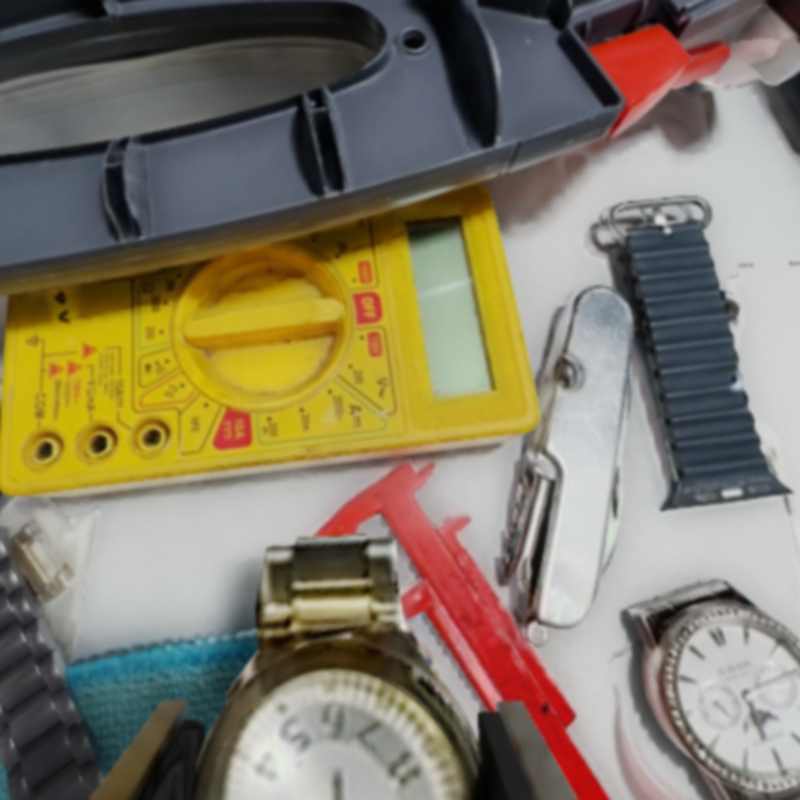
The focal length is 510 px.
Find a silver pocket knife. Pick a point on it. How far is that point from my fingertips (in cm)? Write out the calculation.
Where the fingertips would meet: pixel (341, 775), depth ≈ 7.4 cm
Silver pocket knife: pixel (585, 349), depth ≈ 13.6 cm
Ahead = object depth - fingertip depth = 13.6 - 7.4 = 6.2 cm
Right of the fingertips ≈ 6.1 cm
Down from the fingertips ≈ -6.1 cm
Distance = sqrt(ahead^2 + right^2 + down^2) = sqrt(6.2^2 + 6.1^2 + (-6.1)^2) = 10.6 cm
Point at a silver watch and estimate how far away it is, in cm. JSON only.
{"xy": [783, 764], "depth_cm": 10.9}
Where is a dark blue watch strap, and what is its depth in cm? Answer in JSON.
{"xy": [690, 380], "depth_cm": 13.9}
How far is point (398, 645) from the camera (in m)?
0.074
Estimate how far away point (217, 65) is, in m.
0.135
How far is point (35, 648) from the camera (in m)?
0.118
